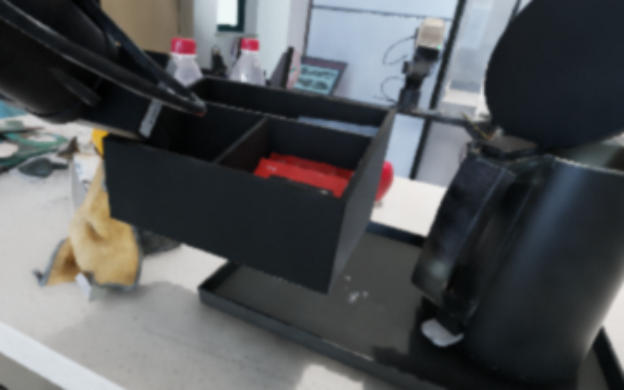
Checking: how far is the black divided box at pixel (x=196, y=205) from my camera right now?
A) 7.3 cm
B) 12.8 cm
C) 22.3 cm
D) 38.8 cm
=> C
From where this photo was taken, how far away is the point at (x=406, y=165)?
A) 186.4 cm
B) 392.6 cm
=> A
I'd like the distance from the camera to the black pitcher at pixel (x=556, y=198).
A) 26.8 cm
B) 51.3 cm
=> A
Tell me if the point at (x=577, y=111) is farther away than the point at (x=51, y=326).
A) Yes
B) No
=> B
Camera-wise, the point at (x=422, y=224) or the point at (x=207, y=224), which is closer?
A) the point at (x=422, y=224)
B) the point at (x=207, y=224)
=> B
